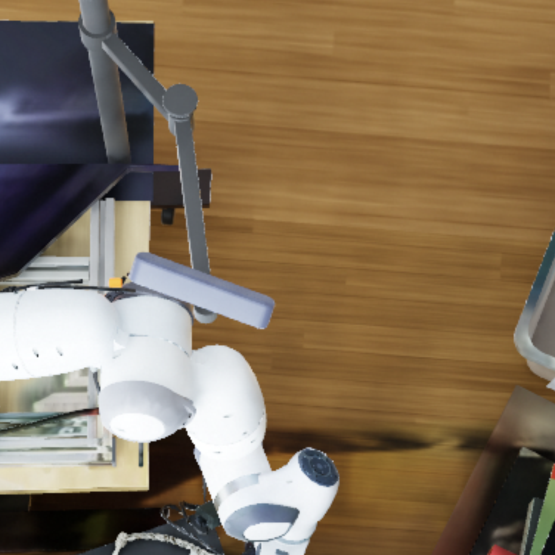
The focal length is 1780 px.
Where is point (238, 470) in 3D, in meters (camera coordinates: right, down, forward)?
(-0.056, 0.277, 2.567)

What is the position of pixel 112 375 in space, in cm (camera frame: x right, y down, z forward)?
(-20.5, 12.2, 223.0)

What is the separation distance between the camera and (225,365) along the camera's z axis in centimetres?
228.9

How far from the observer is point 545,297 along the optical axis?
3.45 metres

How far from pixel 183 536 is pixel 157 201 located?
811 mm

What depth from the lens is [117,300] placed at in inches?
89.70

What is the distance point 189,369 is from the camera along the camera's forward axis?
2.27 metres

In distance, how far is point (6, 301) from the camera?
2.23m

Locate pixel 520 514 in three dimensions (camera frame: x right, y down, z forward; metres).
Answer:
(0.451, 0.440, 3.295)

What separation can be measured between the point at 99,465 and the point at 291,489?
30.5 centimetres

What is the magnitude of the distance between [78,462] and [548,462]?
1060 millimetres

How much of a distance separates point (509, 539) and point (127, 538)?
2.556 ft

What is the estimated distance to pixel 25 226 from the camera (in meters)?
2.71

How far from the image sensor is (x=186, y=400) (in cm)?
224.5

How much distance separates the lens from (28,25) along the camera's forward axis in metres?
2.87

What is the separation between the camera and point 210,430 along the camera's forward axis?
232.2 cm
